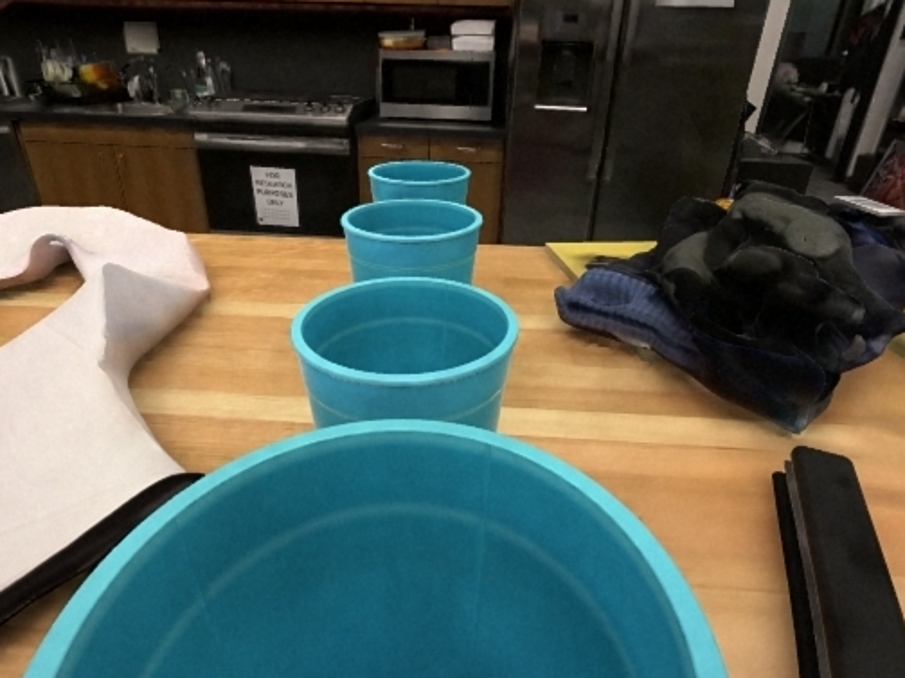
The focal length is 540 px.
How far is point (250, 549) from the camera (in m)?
0.089
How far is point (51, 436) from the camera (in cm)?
26.5
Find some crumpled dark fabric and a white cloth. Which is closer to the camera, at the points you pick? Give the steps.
Crumpled dark fabric: at (754, 373), depth ~ 30.2 cm
White cloth: at (45, 461), depth ~ 25.7 cm
Comparison: 25.7 < 30.2
Answer: white cloth
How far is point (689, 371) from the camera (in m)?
0.354
